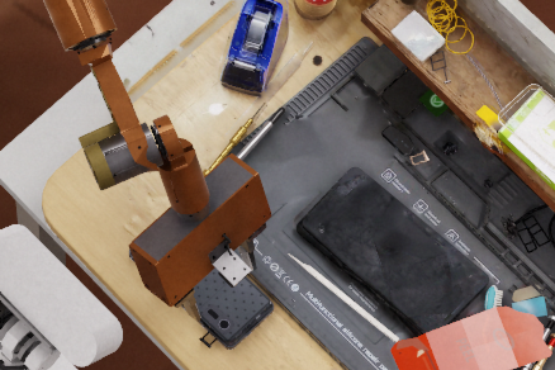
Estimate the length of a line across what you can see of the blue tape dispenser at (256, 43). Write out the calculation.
Physical span ≈ 5.0 cm
Endpoints: (231, 37), (273, 48)
Span in the image = √((273 - 231)² + (48 - 37)²) = 43 px
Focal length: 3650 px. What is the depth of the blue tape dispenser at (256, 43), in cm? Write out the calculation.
Distance from the camera = focal length · physical span / span in the image = 3650 · 5.0 / 43 = 424.4 cm
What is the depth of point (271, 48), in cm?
419.4
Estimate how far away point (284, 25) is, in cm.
423.7
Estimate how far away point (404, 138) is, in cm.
419.2
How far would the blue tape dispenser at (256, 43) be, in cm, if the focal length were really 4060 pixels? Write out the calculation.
Distance from the camera = focal length · physical span / span in the image = 4060 · 5.0 / 43 = 472.1 cm
